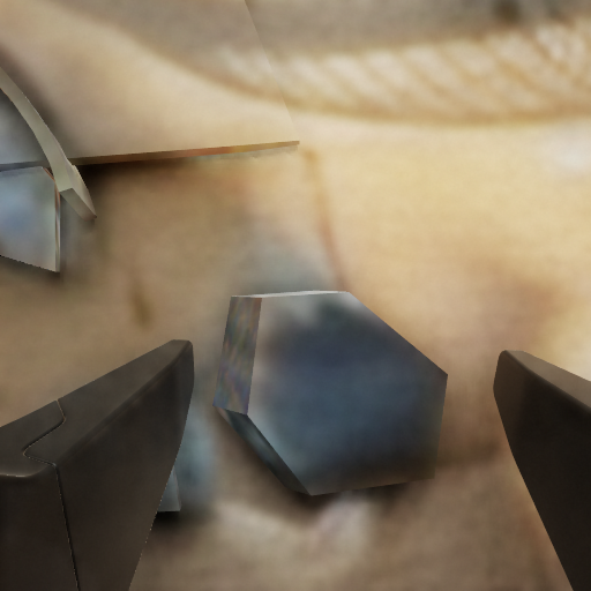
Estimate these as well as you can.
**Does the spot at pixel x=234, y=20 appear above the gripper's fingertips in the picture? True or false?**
True.

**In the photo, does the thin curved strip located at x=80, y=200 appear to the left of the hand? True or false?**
True.

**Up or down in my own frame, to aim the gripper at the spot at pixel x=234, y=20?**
It's up in the gripper's frame.

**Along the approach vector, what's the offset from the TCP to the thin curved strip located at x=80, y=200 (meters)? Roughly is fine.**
Approx. 0.02 meters.

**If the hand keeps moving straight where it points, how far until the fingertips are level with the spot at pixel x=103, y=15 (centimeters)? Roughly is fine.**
Approx. 6 centimeters.

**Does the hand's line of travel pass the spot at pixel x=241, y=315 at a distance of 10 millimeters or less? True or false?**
False.

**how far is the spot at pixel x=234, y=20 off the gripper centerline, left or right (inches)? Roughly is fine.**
Left: 1 inch.

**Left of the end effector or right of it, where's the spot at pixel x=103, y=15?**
Left.

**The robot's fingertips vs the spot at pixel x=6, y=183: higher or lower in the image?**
The robot's fingertips are lower in the image.

